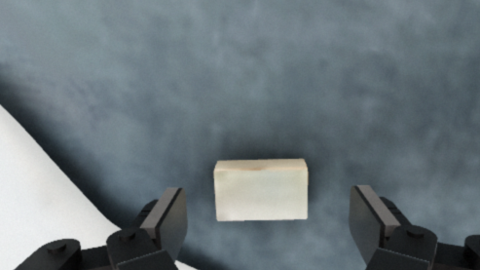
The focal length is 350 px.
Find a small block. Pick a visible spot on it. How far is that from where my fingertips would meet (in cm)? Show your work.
Where the fingertips would meet: pixel (267, 206), depth ≈ 15.2 cm
Small block: pixel (255, 197), depth ≈ 15.3 cm
Forward = object depth - fingertip depth = 15.3 - 15.2 = 0.1 cm
Right of the fingertips ≈ -0.5 cm
Down from the fingertips ≈ -0.4 cm
Distance = sqrt(forward^2 + right^2 + down^2) = sqrt(0.1^2 + (-0.5)^2 + (-0.4)^2) = 0.6 cm
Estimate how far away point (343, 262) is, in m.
0.179
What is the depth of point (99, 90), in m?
0.159
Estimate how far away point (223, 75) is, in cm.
15.6
